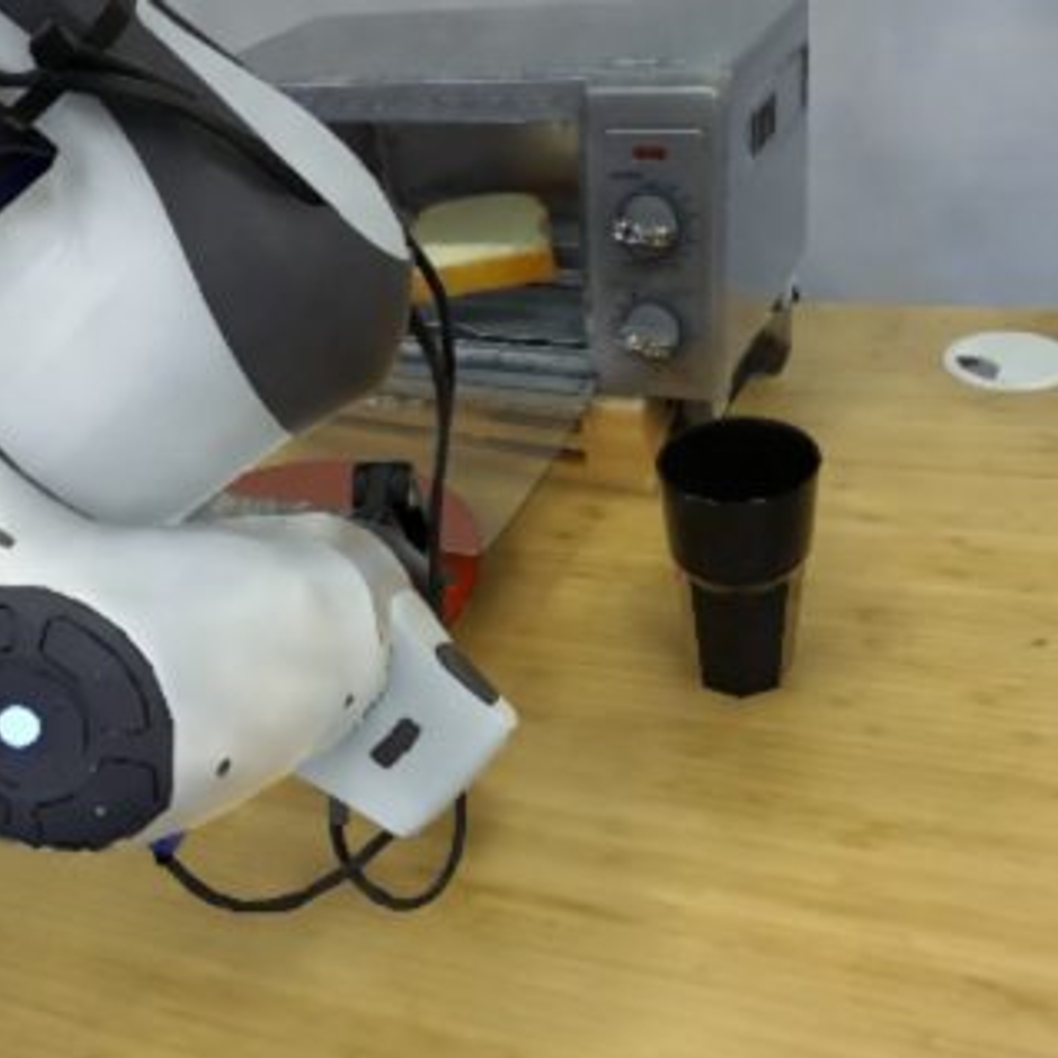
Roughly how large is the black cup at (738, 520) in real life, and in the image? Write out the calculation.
True size ≈ 14.2 cm
Opposite edges: (738, 416), (738, 697)
Size in pixels = 697 - 416 = 281 px
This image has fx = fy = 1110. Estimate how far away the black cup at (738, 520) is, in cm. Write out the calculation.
Distance from the camera = focal length × true size / size in pixels = 1110 × 14.2 / 281 = 56.1 cm
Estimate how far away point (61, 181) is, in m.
0.282
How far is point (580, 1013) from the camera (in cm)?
44.6
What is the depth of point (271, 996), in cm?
46.7
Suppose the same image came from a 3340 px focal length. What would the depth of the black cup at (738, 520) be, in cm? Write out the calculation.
Distance from the camera = focal length × true size / size in pixels = 3340 × 14.2 / 281 = 168.8 cm
